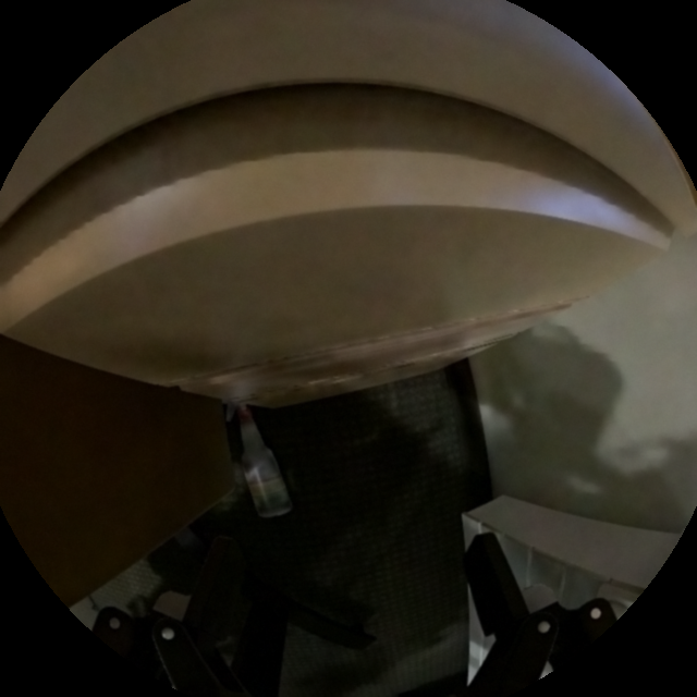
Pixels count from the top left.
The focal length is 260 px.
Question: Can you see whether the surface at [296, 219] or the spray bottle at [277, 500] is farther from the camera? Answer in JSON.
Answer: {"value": "spray bottle at [277, 500]"}

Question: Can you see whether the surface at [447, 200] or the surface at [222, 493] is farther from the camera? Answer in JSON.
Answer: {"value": "surface at [222, 493]"}

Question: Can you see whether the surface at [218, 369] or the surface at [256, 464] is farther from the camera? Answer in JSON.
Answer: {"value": "surface at [256, 464]"}

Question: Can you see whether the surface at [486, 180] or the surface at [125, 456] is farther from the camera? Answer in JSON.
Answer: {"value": "surface at [125, 456]"}

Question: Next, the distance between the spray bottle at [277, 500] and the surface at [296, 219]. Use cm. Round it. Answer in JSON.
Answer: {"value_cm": 63}

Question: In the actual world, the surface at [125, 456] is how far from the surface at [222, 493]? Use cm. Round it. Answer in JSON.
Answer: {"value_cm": 25}

